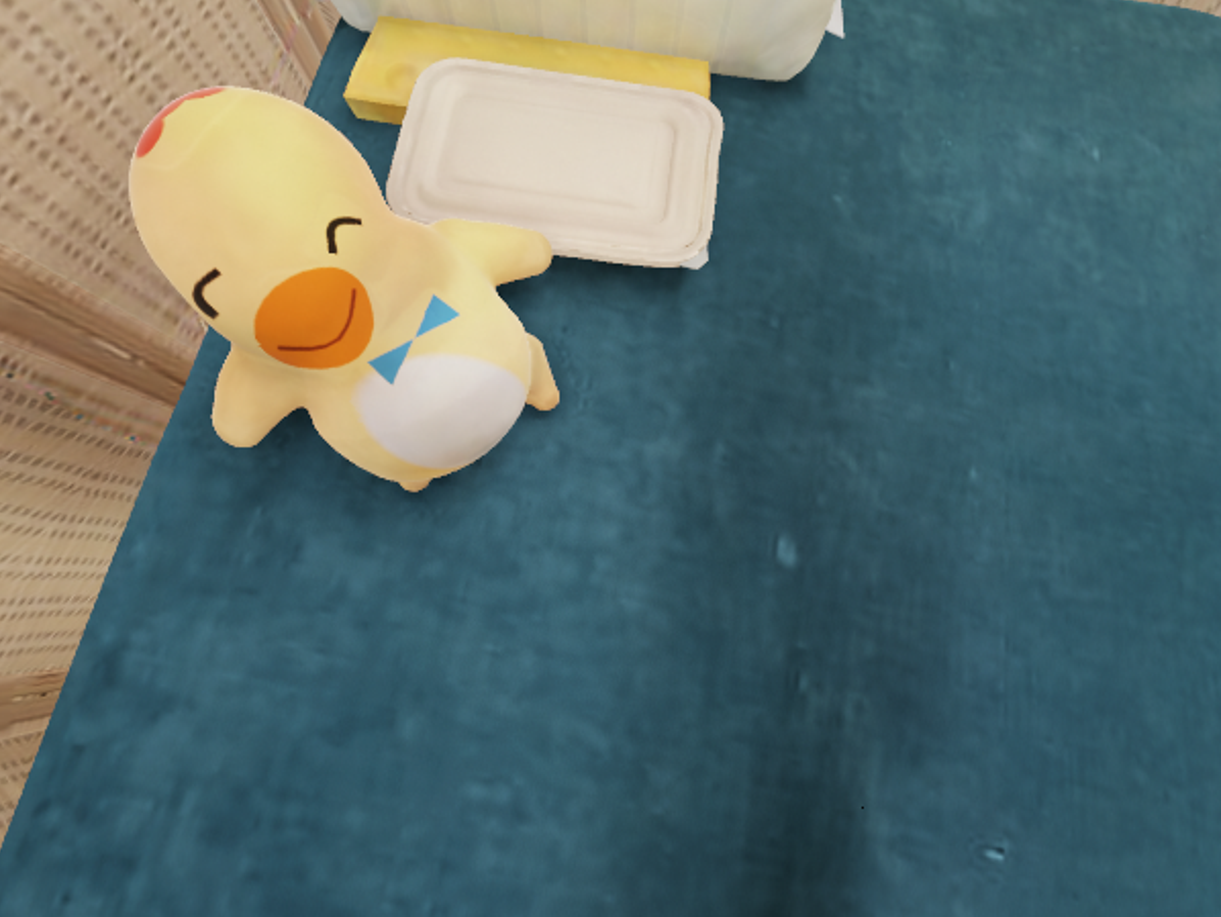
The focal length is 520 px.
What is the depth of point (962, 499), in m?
0.303
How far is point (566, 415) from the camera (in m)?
0.304
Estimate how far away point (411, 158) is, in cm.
30.3
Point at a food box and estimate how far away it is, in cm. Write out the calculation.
Pixel: (503, 129)
Edges: (398, 140), (716, 187)
Size in the image = √((716 - 398)² + (187 - 140)²) = 321 px
Actual size ≈ 18.9 cm
Distance from the camera = focal length × actual size / size in the image = 520 × 18.9 / 321 = 30.6 cm
